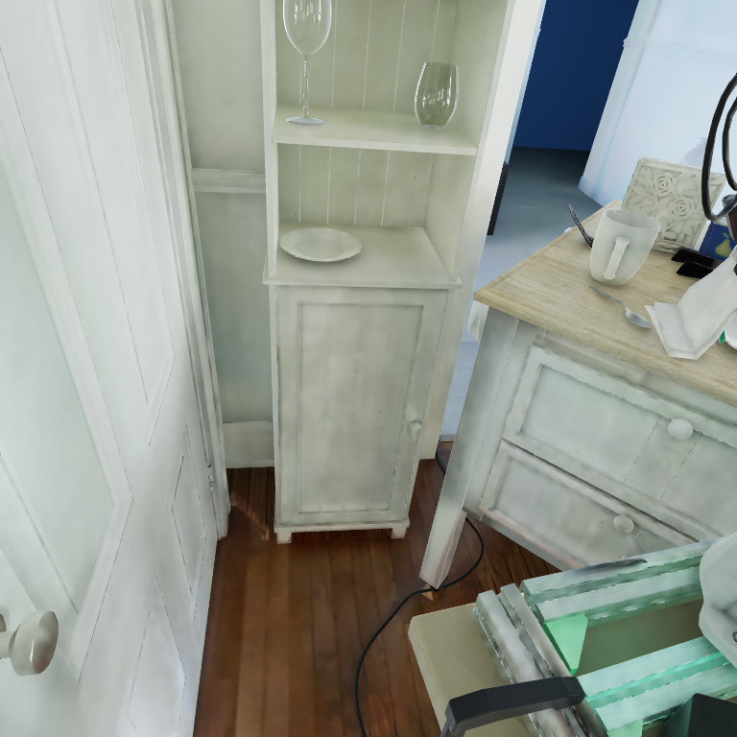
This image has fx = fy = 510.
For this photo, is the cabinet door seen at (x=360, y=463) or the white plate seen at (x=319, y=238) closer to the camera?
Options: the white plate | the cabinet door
the white plate
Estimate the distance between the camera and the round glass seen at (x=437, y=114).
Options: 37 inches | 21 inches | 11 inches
37 inches
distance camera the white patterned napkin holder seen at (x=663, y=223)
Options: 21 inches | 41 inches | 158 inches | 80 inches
41 inches
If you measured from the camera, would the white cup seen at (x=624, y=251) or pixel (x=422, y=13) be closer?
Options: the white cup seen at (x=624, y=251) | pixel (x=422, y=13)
the white cup seen at (x=624, y=251)
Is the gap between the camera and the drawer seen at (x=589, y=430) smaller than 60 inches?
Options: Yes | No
Yes
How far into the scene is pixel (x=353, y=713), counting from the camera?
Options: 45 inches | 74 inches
45 inches
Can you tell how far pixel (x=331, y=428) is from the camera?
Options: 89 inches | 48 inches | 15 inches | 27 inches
48 inches
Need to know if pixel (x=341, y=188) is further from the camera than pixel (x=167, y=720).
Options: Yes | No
Yes
